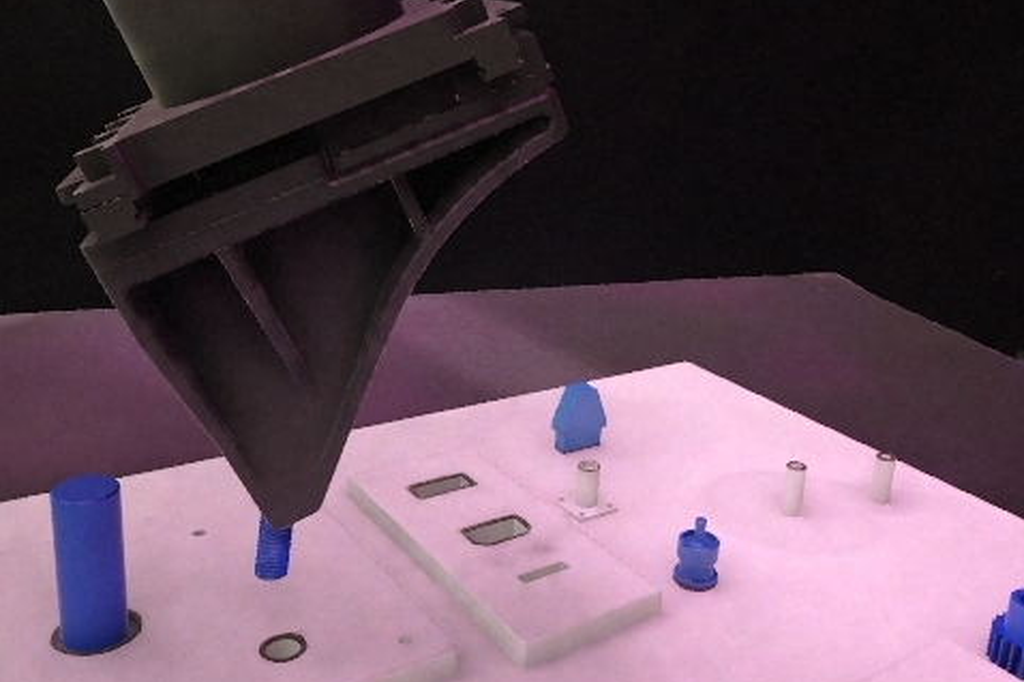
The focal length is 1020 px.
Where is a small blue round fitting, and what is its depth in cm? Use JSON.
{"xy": [703, 552], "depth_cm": 31.9}
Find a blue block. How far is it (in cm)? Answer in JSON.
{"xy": [577, 421], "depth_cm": 40.9}
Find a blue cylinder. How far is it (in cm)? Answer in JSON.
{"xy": [86, 620], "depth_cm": 25.8}
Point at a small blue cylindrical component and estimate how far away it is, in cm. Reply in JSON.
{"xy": [1020, 629], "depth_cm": 29.1}
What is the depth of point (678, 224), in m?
1.082
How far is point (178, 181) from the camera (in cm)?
22.8
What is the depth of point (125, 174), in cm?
18.4
